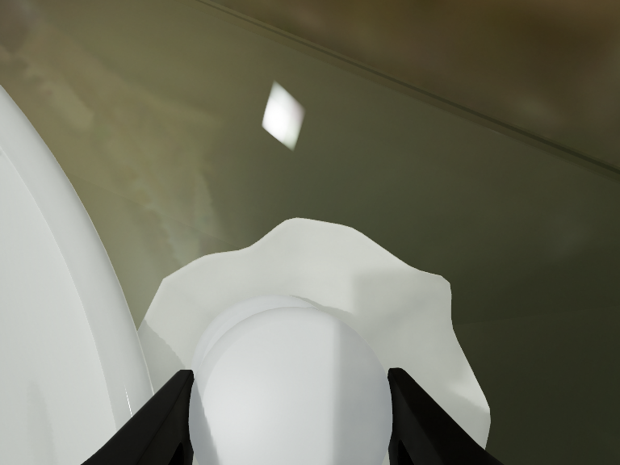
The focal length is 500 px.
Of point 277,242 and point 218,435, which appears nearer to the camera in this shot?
point 218,435

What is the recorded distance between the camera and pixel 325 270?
0.152m

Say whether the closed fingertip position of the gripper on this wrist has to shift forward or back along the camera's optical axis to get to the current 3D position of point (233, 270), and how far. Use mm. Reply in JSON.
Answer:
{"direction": "forward", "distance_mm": 31}

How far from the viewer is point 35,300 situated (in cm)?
17.1

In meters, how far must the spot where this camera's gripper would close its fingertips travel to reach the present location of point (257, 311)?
0.029

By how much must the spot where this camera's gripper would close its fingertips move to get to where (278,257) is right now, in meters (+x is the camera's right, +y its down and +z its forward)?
(-0.005, -0.028, 0.036)

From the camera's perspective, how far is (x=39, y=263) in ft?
0.511

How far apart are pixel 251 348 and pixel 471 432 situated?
68mm

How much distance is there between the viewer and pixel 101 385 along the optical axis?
13.2cm

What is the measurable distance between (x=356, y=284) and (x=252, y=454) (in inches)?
2.51

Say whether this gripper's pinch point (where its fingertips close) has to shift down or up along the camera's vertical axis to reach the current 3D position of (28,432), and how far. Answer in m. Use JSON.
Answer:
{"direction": "down", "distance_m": 0.043}

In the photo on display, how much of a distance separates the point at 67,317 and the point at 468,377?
0.118 m

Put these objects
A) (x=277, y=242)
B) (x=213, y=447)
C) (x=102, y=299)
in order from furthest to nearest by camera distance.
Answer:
1. (x=277, y=242)
2. (x=102, y=299)
3. (x=213, y=447)

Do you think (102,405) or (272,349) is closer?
(272,349)

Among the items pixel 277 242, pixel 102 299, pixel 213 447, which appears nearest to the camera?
pixel 213 447

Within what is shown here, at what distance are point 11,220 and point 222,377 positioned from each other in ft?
0.333

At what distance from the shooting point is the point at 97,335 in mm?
121

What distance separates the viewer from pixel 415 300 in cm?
14.7

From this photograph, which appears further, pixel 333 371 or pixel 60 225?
pixel 60 225

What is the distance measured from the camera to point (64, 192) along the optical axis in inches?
5.08

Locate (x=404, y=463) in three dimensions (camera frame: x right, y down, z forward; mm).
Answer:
(19, 46, 99)

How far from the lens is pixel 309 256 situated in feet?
0.492

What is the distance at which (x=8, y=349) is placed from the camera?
198 millimetres

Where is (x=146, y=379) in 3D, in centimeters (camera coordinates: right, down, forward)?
(-4.0, 3.6, 12.2)

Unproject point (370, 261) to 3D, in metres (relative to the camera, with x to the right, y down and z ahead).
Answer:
(0.017, 0.009, 0.144)

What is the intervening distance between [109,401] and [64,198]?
5.3cm
